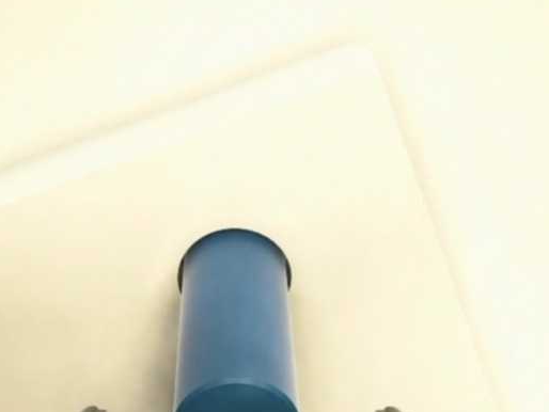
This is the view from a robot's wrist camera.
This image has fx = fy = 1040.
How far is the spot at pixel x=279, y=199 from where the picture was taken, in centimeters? about 15.4 centimeters
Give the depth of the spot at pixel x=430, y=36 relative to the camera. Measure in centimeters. about 15.8 centimeters
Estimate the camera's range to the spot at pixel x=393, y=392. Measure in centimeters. about 17.0 centimeters
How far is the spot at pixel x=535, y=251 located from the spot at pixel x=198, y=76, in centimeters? about 6.4 centimeters
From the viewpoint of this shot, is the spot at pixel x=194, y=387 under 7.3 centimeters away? no
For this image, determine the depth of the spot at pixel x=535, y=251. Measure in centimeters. about 17.6 centimeters
